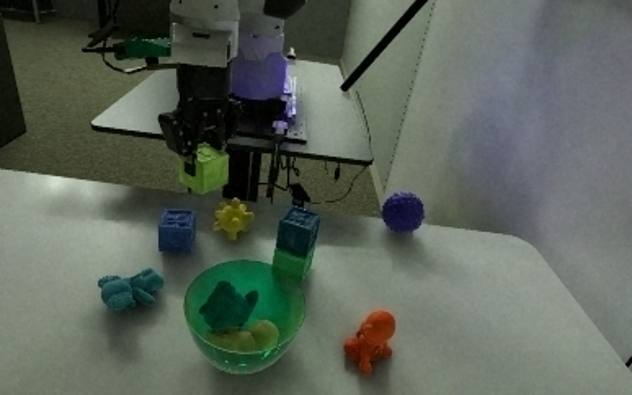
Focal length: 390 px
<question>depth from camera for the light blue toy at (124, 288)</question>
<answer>approx. 21.1 inches</answer>
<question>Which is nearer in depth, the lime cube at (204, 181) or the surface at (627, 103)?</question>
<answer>the lime cube at (204, 181)</answer>
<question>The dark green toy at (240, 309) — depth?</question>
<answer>approx. 20.4 inches</answer>
